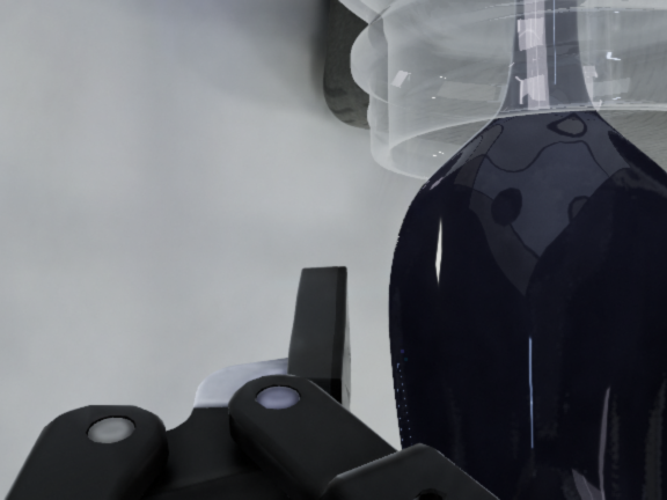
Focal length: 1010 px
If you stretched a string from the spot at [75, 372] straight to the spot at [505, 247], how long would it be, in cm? ~44.1 centimetres
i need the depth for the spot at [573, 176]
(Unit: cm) Roughly 17.1 centimetres.
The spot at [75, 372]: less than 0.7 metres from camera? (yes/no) Yes
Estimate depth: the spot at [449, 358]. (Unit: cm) About 17.6 centimetres from the camera.
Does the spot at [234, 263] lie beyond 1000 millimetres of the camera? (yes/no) No
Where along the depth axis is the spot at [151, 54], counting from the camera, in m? Roughly 0.622 metres from the viewpoint.
